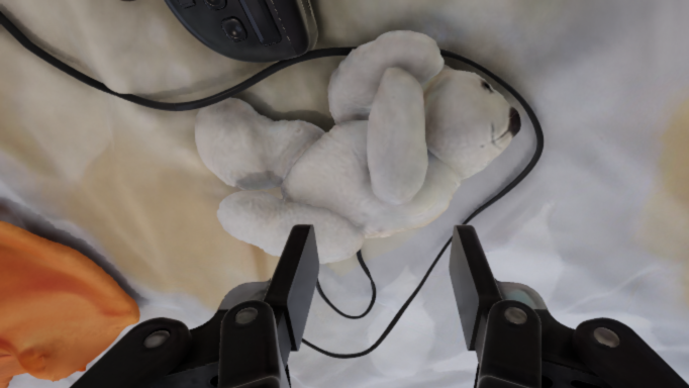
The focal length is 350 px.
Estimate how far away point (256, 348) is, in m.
0.076
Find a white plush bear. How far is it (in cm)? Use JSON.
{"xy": [396, 122], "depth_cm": 16.3}
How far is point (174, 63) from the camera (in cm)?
21.1
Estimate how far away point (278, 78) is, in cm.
22.8
